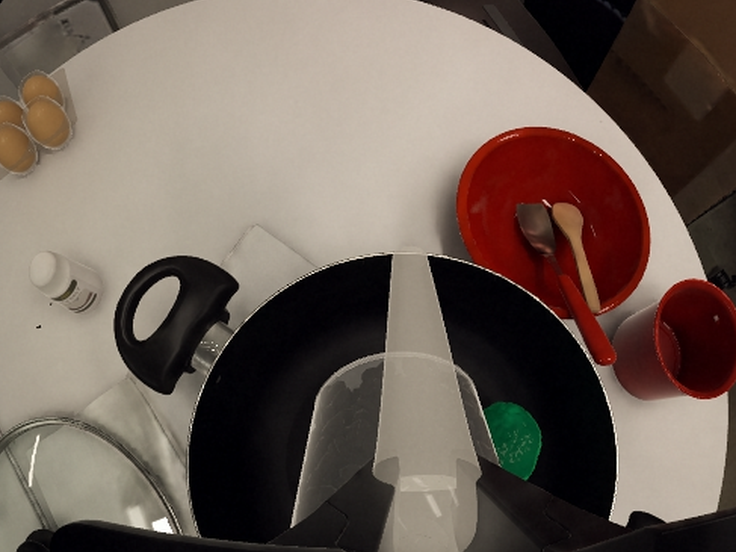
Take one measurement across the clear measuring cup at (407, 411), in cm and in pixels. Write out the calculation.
Real size ≈ 6.3 cm
Edge pixels: (324, 384), (492, 440)
Apparent size = √((492 - 324)² + (440 - 384)²) = 177 px
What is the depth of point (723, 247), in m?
1.20
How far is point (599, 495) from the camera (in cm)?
25.3
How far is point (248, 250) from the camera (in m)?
0.37
